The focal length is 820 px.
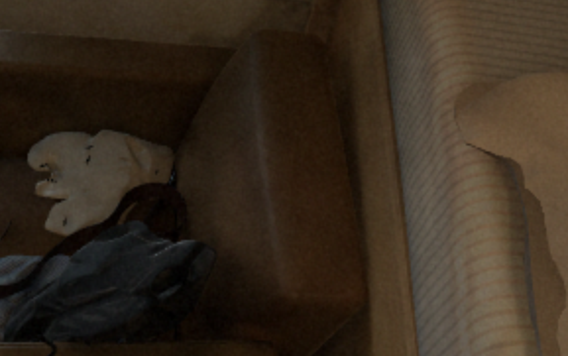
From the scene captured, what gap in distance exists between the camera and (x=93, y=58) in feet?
5.33

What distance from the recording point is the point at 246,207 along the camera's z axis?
136.4 cm

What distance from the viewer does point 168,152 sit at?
179.8 cm

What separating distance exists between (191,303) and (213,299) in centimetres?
19.1

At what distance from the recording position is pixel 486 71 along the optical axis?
1080 mm

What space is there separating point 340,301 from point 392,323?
0.414 feet

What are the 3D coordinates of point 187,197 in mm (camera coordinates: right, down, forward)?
(-188, 39, 1598)

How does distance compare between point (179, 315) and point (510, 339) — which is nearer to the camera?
point (510, 339)

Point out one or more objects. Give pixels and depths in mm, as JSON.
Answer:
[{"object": "brown belt", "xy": [144, 189], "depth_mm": 1664}]

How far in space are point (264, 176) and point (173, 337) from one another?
414 millimetres

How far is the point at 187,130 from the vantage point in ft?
5.77

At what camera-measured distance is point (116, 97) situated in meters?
1.66

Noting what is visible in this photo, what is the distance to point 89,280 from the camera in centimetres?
130.3

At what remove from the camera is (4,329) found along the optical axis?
1.40m

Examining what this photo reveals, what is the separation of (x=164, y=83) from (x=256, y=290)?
0.55 m

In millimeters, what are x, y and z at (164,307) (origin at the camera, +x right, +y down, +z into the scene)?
(-180, 195, 1223)
